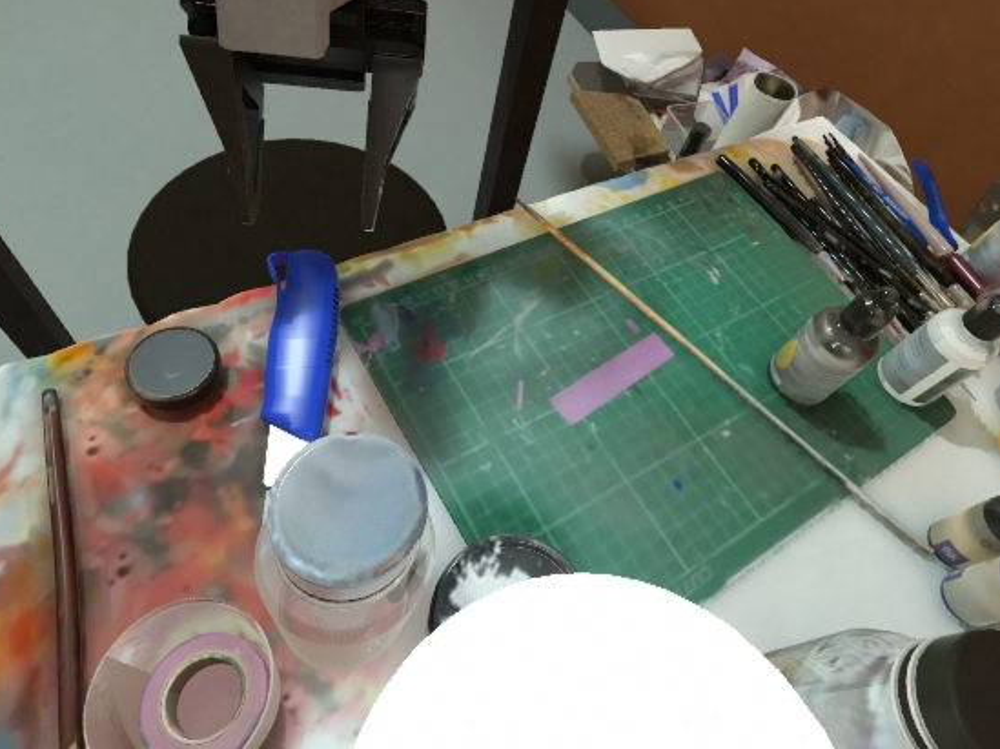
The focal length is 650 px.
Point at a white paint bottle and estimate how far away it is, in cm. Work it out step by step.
Position in the image: (944, 352)
Opposite edges: (890, 393), (970, 333)
Span in pixels = sqrt((970 - 890)^2 + (393 - 333)^2) = 100 px
Real span: about 5.7 cm
Distance from the camera = focal length * real span / span in pixels = 650 * 5.7 / 100 = 37.0 cm
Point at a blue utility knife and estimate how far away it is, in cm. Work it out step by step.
Position in the image: (301, 341)
Opposite edges: (264, 385), (329, 387)
Span in pixels = sqrt((329 - 264)^2 + (387 - 385)^2) = 65 px
Real span: about 3.1 cm
Distance from the camera = focal length * real span / span in pixels = 650 * 3.1 / 65 = 31.0 cm
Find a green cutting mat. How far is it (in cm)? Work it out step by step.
Position in the image: (501, 429)
Opposite edges: (394, 288), (731, 581)
Span in pixels = sqrt((731 - 394)^2 + (581 - 288)^2) = 447 px
Real span: about 23.0 cm
Distance from the camera = focal length * real span / span in pixels = 650 * 23.0 / 447 = 33.4 cm
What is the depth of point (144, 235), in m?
0.734
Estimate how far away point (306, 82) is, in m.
0.329
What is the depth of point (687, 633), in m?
0.077
